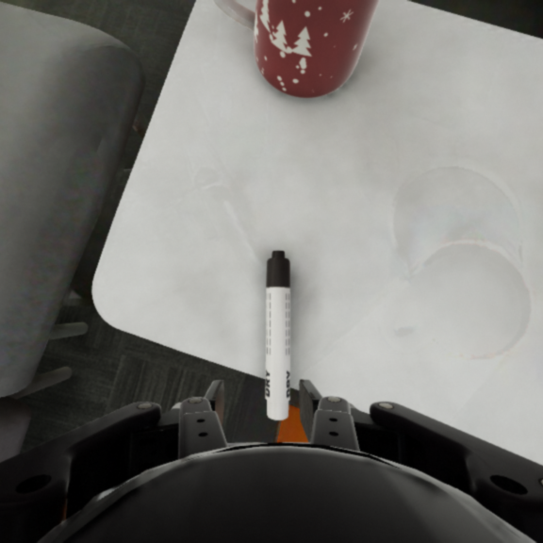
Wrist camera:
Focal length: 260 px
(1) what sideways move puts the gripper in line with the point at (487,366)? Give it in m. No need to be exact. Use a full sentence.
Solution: The left/right displacement of the point at (487,366) relative to the tool tip is 0.17 m to the right.
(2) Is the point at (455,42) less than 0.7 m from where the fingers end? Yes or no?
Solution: yes
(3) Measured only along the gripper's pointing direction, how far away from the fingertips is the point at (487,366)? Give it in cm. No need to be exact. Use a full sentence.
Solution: Projected onto the approach axis, the distance from the fingertips to the point at (487,366) comes to 5 cm.
